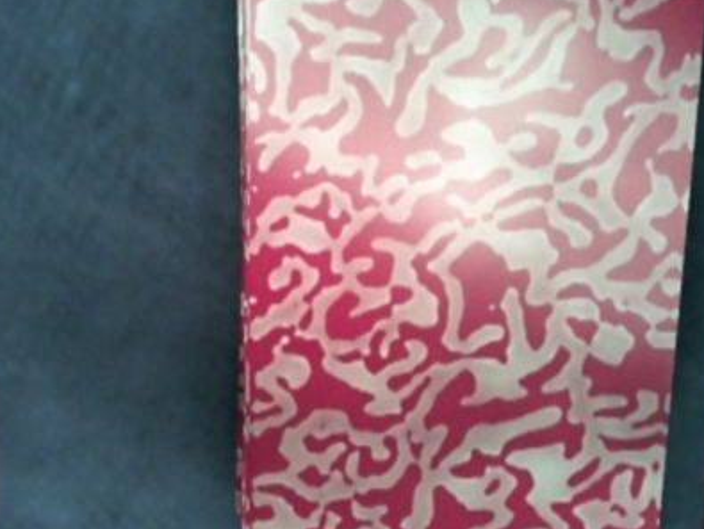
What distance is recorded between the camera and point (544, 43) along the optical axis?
0.157 m

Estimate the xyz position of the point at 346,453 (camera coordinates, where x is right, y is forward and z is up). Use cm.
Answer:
(-0.1, 17.2, -2.6)

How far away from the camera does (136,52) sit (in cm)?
17.4

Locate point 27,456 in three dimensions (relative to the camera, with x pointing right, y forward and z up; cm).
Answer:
(-5.0, 19.0, -2.9)

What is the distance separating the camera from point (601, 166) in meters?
0.161

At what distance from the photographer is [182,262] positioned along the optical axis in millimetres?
181

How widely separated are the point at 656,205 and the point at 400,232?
33 millimetres

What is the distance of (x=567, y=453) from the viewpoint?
172 mm

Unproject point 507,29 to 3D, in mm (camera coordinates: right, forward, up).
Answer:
(19, 157, 30)

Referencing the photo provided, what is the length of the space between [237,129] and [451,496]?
0.195 ft

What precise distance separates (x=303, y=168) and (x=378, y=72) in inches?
0.62

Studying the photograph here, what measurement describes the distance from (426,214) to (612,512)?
0.050 m

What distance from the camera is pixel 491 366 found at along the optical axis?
6.64 inches

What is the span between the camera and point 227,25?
0.566ft

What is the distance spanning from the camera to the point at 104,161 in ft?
0.583

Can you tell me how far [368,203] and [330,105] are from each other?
0.045ft

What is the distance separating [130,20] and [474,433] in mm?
74

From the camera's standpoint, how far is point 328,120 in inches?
6.30

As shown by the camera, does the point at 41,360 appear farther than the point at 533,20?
Yes
